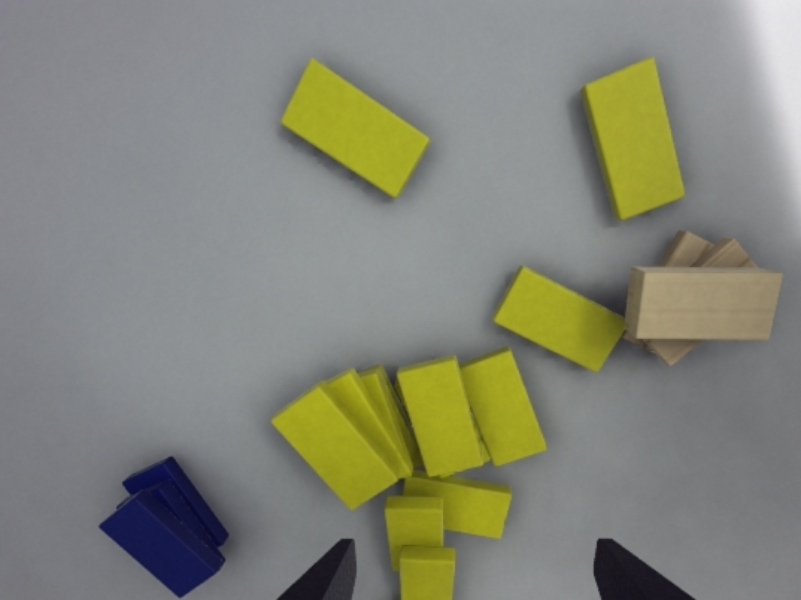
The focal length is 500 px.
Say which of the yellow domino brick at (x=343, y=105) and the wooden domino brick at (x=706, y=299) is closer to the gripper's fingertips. the wooden domino brick
